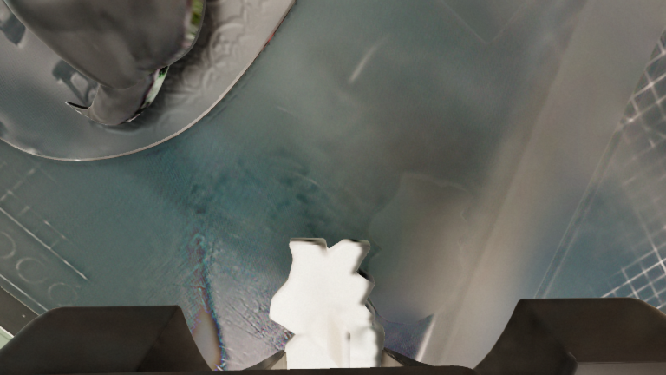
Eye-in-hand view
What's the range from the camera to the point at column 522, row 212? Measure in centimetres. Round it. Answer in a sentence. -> The camera is separated from the point at column 522, row 212 by 18 centimetres.
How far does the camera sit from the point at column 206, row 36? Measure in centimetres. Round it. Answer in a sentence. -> The point at column 206, row 36 has a depth from the camera of 14 centimetres.
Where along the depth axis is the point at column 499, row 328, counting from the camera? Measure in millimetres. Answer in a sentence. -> From the lens, the point at column 499, row 328 is about 200 millimetres away.
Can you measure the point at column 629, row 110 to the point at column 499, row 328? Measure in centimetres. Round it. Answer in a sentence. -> Measured in 3D, the distance from the point at column 629, row 110 to the point at column 499, row 328 is 14 centimetres.
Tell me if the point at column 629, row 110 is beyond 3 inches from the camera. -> yep
